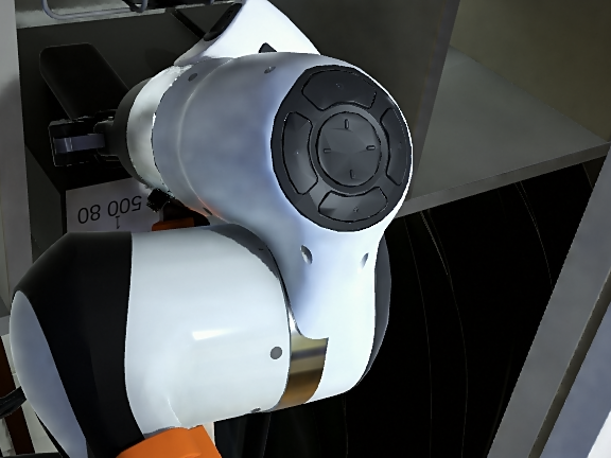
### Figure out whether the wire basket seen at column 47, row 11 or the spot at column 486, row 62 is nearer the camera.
the wire basket seen at column 47, row 11

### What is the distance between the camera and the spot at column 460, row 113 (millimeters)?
1001 mm

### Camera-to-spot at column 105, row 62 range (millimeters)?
716 mm

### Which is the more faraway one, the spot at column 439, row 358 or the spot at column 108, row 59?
the spot at column 439, row 358

